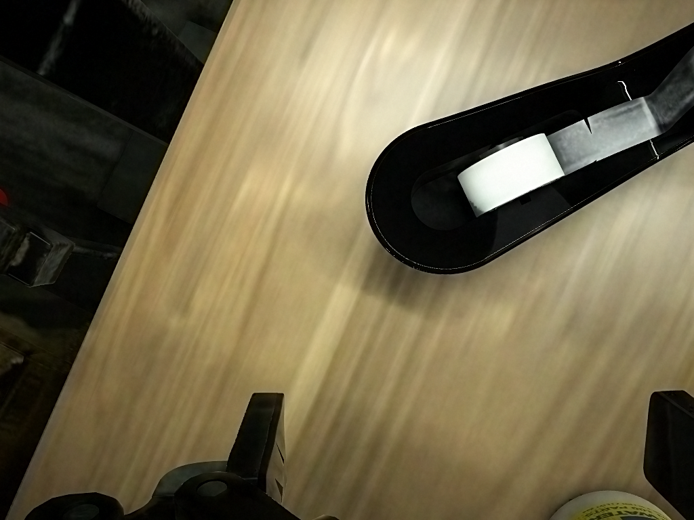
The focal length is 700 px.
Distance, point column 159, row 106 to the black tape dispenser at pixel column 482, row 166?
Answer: 17.3 inches
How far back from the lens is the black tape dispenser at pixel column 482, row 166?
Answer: 11.0 inches
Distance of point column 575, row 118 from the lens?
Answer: 11.8 inches
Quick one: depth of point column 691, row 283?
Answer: 13.1 inches
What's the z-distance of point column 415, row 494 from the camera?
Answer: 13.4 inches
